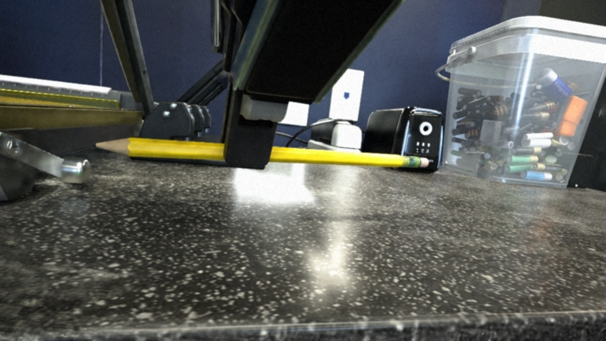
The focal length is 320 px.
Prompt: I'd like the distance from the camera to the yellow pencil near (x=392, y=160). (Unit: centimeters) No need to be exact. Just the number.
Response: 20

Prompt: How much distance separates the camera from the spot at (x=437, y=82) (centimeters)? No need to be exact. Just the number.
Response: 76

Prompt: Verify: the spot at (x=181, y=180) has smaller depth from the camera than the spot at (x=544, y=273).
Response: no

Prompt: What's the z-distance of the spot at (x=560, y=271) from the camera (centimeters)? No need to be exact. Just the number.
Response: 17

Prompt: Depth estimate for the spot at (x=83, y=267), please. (Unit: centimeters) No need to be exact. Just the number.
Response: 12

Prompt: Please report the distance between the lens and the spot at (x=195, y=107). (Unit: centimeters) No need to be exact. Just the number.
Response: 44

Prompt: Estimate the distance from the camera to the spot at (x=550, y=224). (Unit: centimeters) No need to be exact. Just the number.
Response: 27

Prompt: How far is the spot at (x=550, y=224) to the yellow pencil near (x=392, y=160) (centimeters)? No need to be exact. Just the number.
Response: 18

